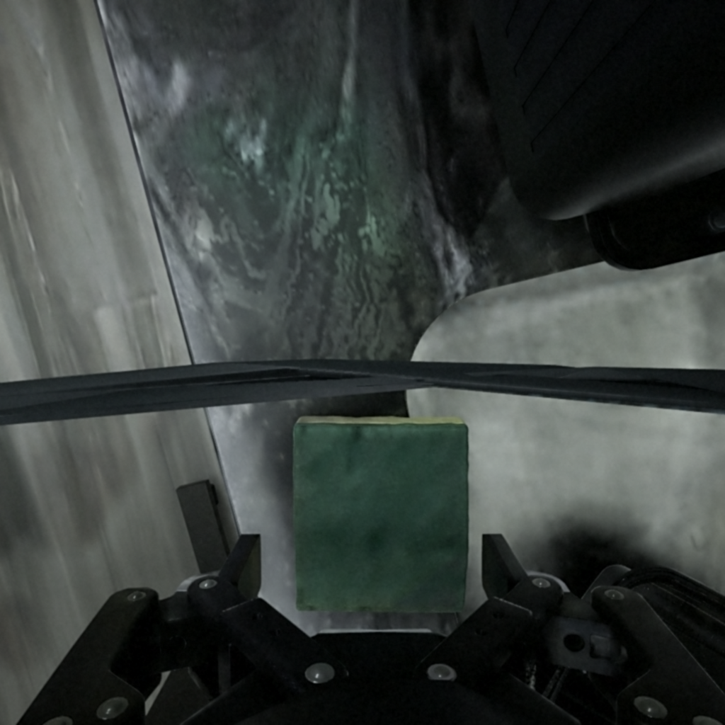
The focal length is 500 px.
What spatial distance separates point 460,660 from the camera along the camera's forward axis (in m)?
0.11

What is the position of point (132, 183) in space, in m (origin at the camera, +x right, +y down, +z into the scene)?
(-0.488, -0.380, 1.055)

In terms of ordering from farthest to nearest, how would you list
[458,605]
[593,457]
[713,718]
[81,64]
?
[81,64] → [593,457] → [458,605] → [713,718]

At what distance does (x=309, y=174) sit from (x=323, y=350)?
7.3 centimetres

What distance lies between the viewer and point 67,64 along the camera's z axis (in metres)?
1.03

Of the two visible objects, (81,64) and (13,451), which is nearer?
(81,64)

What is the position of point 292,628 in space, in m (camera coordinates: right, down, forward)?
(-0.017, 0.064, 0.119)

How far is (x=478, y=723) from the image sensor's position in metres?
0.07

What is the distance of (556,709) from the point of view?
10.2 cm

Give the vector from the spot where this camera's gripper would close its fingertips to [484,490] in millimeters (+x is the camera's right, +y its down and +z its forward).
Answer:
(86, 19, 158)

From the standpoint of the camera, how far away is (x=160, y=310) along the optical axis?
3.535ft

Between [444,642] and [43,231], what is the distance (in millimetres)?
1230

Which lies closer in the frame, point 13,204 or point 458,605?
point 458,605

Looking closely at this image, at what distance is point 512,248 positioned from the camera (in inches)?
8.21

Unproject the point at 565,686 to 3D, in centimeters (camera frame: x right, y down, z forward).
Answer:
(15.3, 24.5, 37.5)

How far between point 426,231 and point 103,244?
1055mm

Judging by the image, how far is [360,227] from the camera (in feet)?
0.68

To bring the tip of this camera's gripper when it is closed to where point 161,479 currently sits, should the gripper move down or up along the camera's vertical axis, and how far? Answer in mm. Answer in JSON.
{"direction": "down", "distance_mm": 187}

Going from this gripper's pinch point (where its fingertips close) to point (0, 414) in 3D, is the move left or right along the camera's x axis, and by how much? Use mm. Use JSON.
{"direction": "left", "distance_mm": 101}

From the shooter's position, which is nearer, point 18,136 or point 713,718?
point 713,718

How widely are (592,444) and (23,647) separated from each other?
4.488 feet

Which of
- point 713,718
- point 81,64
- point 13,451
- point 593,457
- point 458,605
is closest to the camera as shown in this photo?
point 713,718

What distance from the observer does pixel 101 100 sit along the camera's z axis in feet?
3.41

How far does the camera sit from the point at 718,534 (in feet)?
1.22

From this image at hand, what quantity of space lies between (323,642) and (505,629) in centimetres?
4.5

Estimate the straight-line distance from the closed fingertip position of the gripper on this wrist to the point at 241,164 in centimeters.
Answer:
16.6

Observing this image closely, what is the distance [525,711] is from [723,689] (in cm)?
40.6
